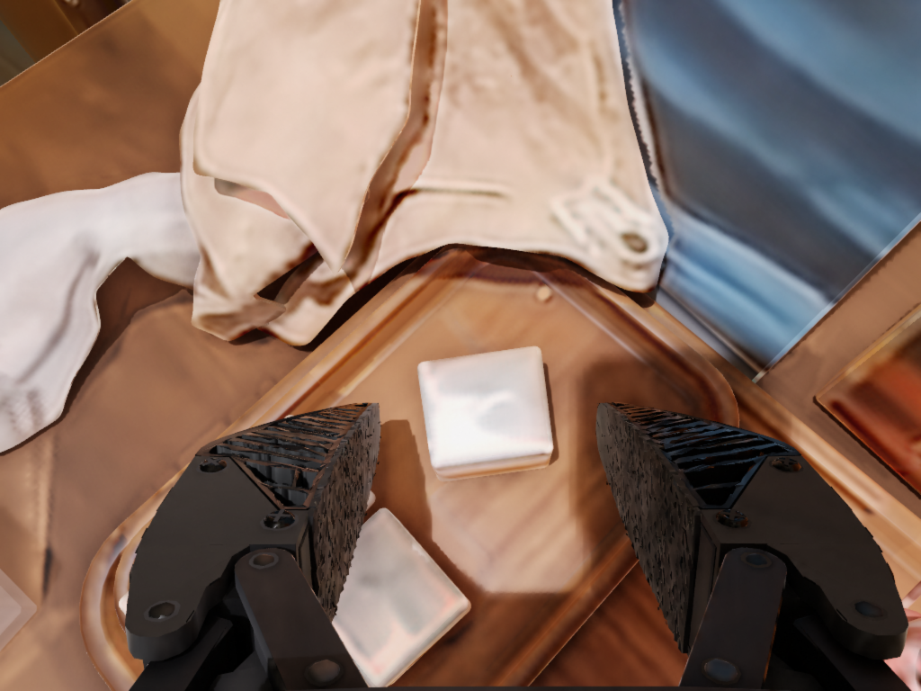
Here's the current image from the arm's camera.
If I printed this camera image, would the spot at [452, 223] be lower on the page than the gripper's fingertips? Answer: No.
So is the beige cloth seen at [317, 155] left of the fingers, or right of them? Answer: Left.
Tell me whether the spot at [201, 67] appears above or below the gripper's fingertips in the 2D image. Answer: Above.
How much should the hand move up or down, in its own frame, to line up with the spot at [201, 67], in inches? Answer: Up: 3.5 inches.
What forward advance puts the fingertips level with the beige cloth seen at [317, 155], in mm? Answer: 21 millimeters.
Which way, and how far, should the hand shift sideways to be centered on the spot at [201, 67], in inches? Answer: Left: 3.9 inches.
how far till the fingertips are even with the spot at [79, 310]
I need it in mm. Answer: 40 millimeters.
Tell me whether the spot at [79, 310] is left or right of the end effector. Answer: Left.
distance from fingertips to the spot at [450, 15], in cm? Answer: 11.0 centimeters.
